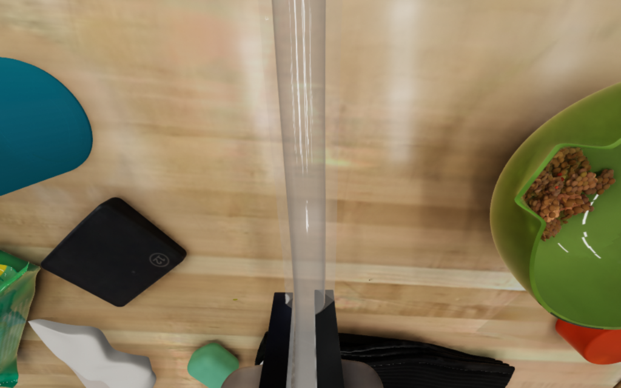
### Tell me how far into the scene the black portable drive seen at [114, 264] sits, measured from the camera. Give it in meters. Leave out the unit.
0.244

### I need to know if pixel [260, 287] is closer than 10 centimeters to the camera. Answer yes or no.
No

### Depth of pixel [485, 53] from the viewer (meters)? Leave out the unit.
0.182

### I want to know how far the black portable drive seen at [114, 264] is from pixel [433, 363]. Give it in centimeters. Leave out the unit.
39.3

